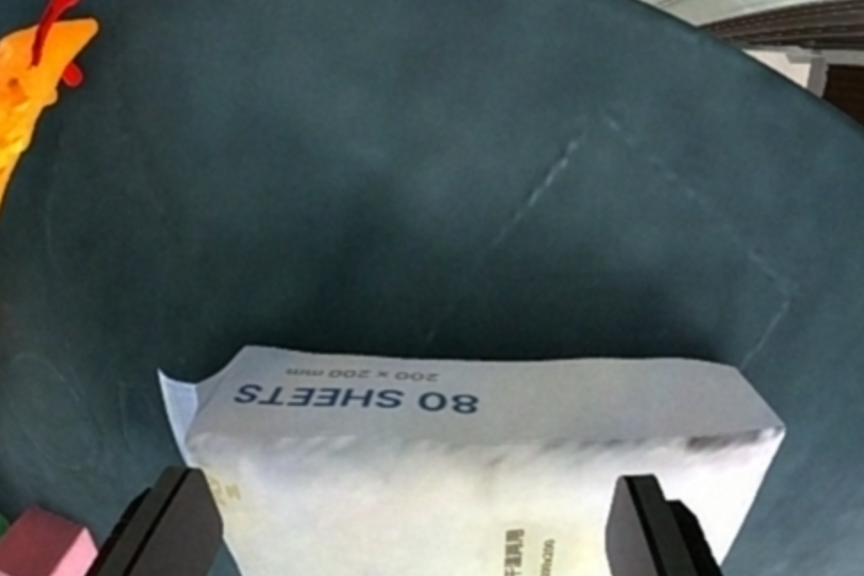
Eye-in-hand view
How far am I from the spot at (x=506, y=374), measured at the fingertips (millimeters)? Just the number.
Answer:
109
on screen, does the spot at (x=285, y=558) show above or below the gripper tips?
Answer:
below
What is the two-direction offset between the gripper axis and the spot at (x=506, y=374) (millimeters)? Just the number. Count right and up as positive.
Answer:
28, -30
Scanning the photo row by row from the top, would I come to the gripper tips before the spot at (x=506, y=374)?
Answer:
no
